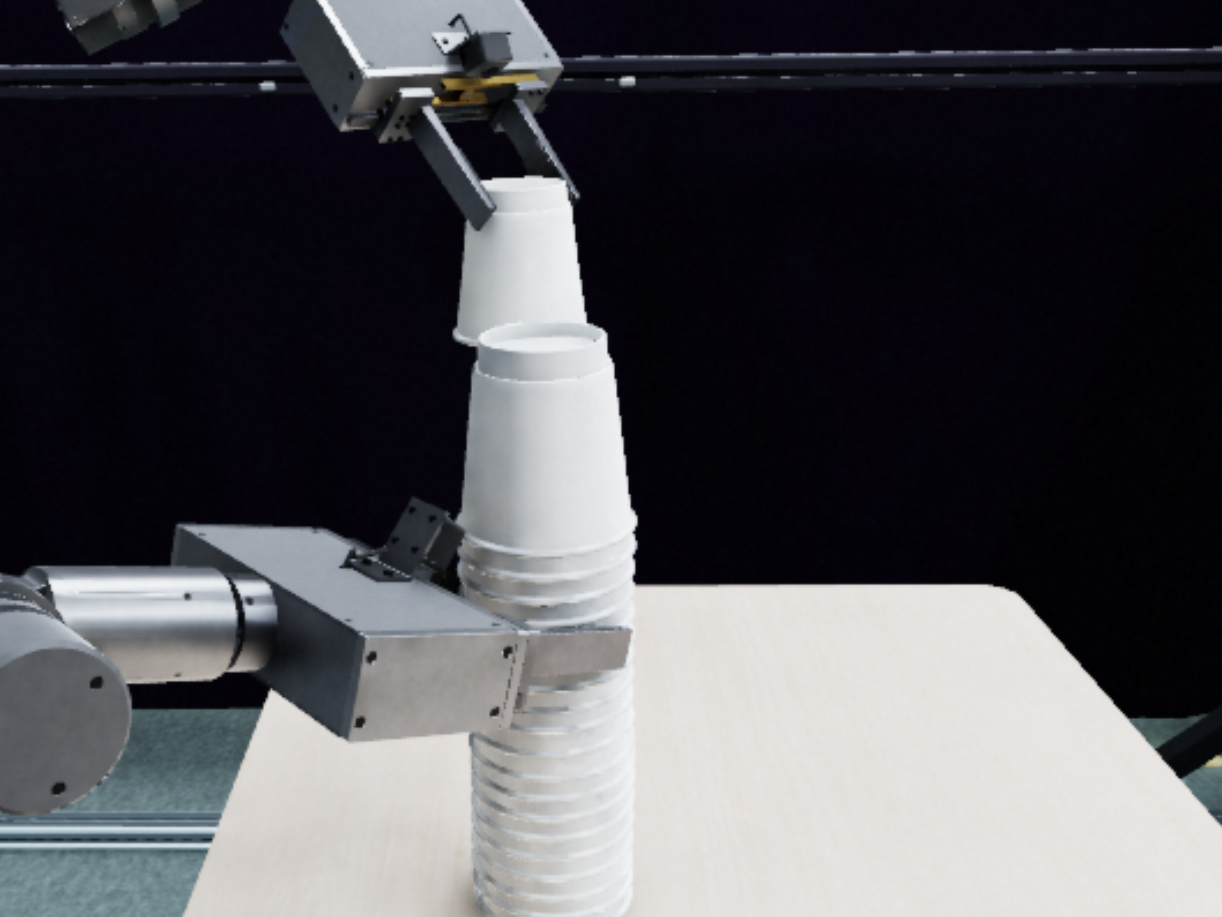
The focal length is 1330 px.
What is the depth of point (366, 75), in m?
0.788
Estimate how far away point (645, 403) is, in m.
2.102
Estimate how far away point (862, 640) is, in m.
1.022
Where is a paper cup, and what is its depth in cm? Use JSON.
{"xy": [539, 386], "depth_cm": 59.1}
